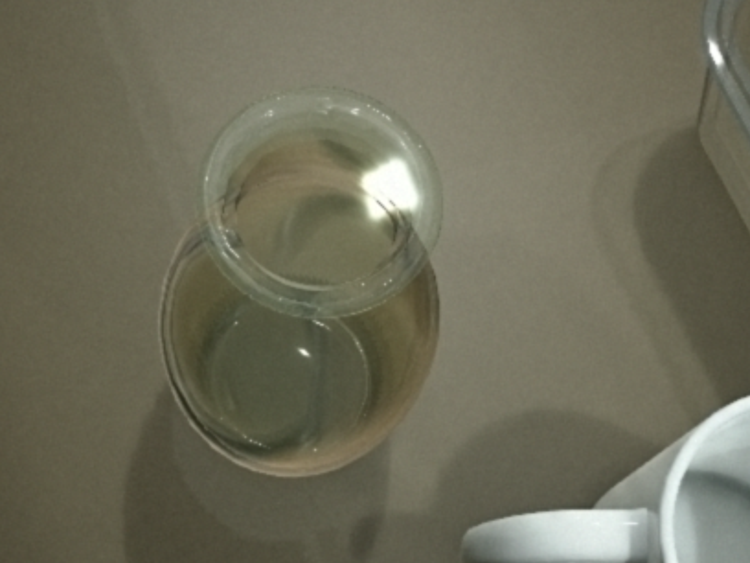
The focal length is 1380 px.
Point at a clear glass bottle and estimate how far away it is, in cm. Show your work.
Pixel: (284, 194)
Edges: (165, 277), (437, 285)
Apparent size = √((437 − 165)² + (285 − 277)²) = 272 px
Real size ≈ 7.4 cm
Depth = focal length × real size / apparent size = 1380 × 7.4 / 272 = 37.5 cm
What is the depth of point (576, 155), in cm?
49.7
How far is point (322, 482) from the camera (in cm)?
46.1
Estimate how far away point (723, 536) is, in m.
0.45
